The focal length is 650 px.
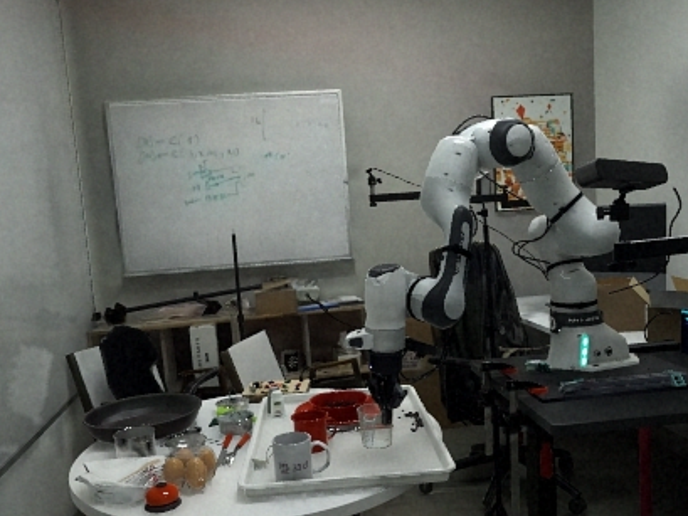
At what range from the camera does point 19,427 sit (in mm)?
2213

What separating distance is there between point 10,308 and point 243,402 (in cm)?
96.1

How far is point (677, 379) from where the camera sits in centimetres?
152.3

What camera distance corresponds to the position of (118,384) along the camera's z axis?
8.893 ft

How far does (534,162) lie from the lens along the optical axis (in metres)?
1.492

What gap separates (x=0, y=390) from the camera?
6.872 ft

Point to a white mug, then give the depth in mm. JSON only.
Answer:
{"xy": [298, 451], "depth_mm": 1304}

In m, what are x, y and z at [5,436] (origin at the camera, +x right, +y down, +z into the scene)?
(-1.089, 0.579, 2.095)

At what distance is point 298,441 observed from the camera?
4.514 ft

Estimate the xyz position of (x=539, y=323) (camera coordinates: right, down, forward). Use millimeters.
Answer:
(892, 302, 2909)

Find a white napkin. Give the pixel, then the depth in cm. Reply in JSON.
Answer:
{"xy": [132, 486], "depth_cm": 129.7}

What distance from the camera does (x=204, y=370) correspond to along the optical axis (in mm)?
3019

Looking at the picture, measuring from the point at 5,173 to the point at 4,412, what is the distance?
0.835 metres

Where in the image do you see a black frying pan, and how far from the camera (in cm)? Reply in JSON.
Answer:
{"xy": [153, 414], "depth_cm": 190.1}

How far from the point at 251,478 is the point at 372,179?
98.8cm

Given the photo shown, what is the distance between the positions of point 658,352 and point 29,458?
7.013 feet

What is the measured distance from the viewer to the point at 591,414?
1.389 m
